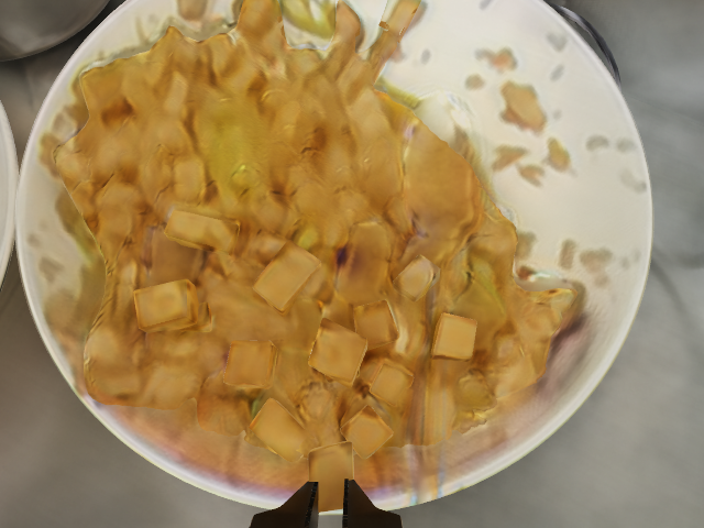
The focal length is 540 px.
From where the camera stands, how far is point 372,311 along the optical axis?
0.707 ft

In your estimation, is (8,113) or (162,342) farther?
(8,113)

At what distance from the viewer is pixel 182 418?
20.1cm

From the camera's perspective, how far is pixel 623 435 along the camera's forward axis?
0.774 ft

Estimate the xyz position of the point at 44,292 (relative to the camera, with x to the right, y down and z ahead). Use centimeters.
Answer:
(-11.9, 1.1, 20.7)

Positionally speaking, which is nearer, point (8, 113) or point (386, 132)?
point (386, 132)

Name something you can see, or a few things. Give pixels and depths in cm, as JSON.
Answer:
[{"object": "golden-orange food cube", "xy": [329, 463], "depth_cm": 15.0}]

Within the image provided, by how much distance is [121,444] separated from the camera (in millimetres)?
233

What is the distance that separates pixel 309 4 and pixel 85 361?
0.199 meters

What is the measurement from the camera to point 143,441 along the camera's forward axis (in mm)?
189

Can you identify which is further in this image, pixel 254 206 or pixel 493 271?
pixel 493 271

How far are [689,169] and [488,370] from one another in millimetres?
164

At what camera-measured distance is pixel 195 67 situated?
241 mm

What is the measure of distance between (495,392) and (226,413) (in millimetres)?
105

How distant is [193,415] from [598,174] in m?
0.197

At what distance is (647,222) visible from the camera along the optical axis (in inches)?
8.50

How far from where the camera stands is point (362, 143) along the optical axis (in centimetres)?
25.2

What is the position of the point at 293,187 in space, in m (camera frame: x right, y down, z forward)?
(-0.025, -0.032, 0.225)
